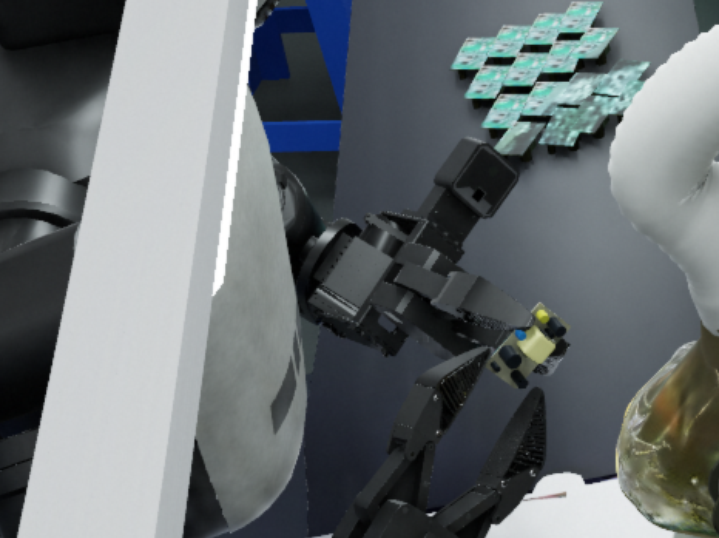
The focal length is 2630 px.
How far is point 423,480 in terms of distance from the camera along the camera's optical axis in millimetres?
1754

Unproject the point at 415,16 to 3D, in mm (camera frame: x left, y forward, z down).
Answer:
(-59, 2737, -263)

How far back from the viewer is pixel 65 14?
4.972 feet

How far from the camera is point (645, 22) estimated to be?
2.621 metres

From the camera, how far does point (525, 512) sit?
204.7 centimetres

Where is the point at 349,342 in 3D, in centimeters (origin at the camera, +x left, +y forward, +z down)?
(0.9, 228.8, 6.4)

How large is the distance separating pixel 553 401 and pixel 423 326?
0.989ft

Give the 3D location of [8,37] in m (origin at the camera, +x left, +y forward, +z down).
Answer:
(0.203, 1.526, -0.134)

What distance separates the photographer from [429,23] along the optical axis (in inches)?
106.96

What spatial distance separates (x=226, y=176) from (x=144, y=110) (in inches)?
1.18

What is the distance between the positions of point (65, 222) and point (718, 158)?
1.085 meters

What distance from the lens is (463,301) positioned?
1805mm

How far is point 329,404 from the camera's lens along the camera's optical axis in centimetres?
222.1

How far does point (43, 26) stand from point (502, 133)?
3.415ft

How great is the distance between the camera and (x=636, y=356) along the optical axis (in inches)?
85.80

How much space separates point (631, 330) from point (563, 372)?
0.073 metres

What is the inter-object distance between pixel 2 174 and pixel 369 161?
3.593ft

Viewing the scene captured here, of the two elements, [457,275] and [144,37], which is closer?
[144,37]

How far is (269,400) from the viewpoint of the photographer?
5.314ft
